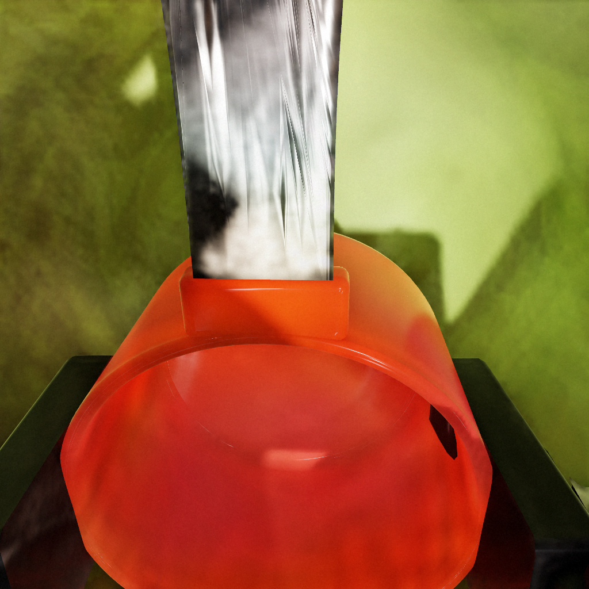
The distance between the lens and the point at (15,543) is 5 cm.
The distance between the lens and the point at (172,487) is 9 cm.
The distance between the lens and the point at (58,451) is 6 cm.
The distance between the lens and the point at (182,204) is 13 cm.
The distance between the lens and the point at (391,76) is 12 cm.
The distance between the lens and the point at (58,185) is 12 cm.
